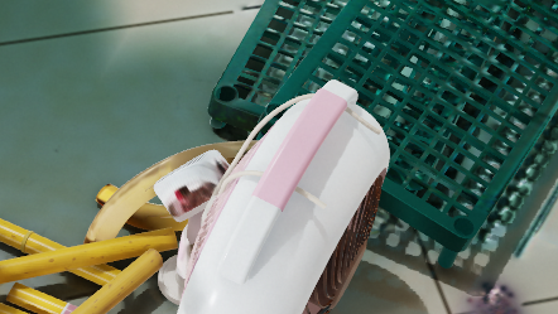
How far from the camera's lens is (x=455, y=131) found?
2099 millimetres

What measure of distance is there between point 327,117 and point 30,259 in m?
0.338

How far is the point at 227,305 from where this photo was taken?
5.861ft

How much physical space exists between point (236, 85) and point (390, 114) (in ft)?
0.493

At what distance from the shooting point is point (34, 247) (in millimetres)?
2022

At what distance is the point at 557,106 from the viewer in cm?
214.8

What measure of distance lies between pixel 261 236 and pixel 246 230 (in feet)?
0.042

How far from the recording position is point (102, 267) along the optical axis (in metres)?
2.011

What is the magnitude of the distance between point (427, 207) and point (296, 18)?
0.284 metres

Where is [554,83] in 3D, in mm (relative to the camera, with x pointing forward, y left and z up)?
(2167, -267, 71)

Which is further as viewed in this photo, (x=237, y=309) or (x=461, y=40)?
(x=461, y=40)

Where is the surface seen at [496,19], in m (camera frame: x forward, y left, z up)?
(2.236, -0.217, 0.137)

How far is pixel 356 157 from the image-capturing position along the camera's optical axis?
6.012ft

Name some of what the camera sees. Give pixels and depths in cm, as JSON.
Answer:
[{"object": "yellow pole", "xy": [29, 238], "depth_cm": 202.5}, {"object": "green grid shelf", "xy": [240, 111], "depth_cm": 212.4}]

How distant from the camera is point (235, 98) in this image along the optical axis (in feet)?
6.994

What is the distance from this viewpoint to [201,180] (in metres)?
1.917

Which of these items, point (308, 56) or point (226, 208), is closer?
point (226, 208)

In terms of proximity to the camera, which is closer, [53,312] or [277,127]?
[277,127]
